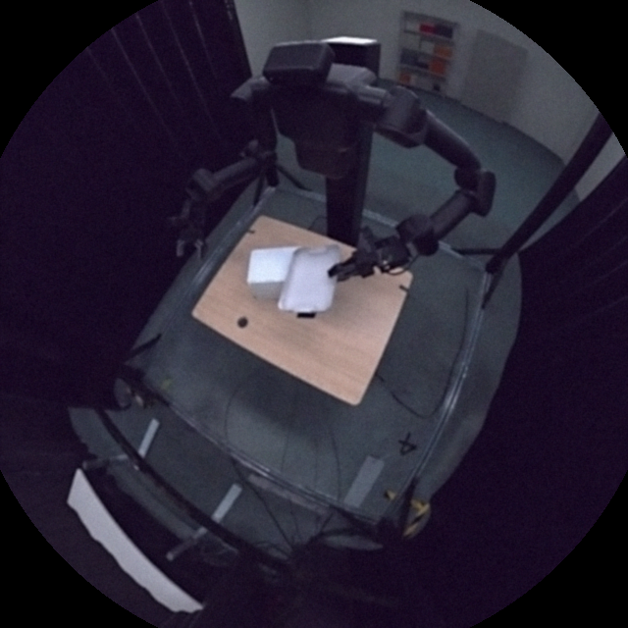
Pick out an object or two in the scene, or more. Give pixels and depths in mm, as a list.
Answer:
- white box lid (304,285): 790 mm

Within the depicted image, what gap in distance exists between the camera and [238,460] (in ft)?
4.268

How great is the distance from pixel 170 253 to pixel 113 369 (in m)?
1.005

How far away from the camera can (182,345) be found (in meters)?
1.612

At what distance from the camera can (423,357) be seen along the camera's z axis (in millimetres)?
1451

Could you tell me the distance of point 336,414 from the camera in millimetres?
1384

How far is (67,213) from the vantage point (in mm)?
775

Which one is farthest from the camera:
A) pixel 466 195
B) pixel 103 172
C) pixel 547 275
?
pixel 547 275

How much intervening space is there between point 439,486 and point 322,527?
0.799 meters

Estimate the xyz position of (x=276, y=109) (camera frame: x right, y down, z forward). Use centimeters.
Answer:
(-10.3, -55.9, 48.8)

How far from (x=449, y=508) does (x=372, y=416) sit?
79.4 cm

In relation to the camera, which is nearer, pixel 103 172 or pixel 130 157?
pixel 103 172

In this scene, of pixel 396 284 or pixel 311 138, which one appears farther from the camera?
pixel 396 284

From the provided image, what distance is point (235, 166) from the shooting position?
2.455 feet

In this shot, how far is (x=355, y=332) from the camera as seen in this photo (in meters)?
0.908

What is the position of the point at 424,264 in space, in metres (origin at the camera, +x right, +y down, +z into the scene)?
(0.837, -0.376, 1.676)

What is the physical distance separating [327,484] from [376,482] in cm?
30.5

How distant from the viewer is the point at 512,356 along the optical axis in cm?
132.4
